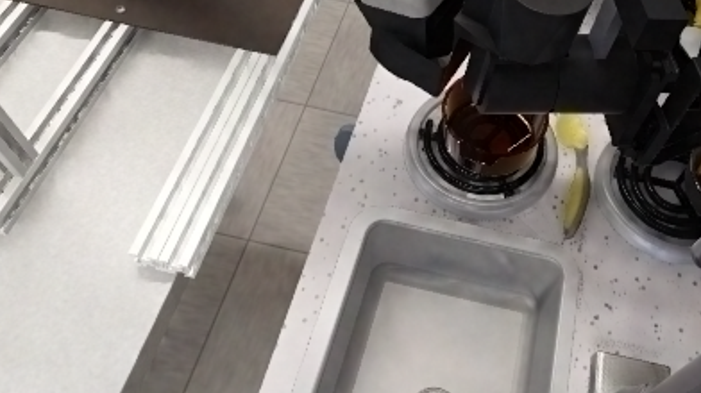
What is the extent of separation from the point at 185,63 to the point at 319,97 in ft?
2.64

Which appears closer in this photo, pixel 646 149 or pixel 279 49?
pixel 646 149

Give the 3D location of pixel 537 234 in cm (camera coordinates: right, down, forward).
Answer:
(15.1, 3.1, 51.5)

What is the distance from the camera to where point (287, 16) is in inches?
21.36

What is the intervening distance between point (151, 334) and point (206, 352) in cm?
68.9

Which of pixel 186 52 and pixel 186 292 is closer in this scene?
pixel 186 52

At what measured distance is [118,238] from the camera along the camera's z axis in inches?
18.85

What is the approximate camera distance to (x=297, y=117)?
132.6 centimetres

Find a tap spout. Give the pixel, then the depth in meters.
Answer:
[680, 392], 0.334 meters

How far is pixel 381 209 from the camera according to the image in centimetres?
53.1

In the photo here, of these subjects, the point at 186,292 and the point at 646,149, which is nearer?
the point at 646,149

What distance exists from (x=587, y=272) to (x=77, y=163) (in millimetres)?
388

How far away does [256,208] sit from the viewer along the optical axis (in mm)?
1232

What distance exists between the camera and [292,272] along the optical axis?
1168 millimetres

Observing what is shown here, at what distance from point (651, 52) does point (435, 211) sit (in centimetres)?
21.2

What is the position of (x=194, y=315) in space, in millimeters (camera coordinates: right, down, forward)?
(-244, 187, 1144)

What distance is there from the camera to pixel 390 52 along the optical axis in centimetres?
44.3

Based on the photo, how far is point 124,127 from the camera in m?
0.52
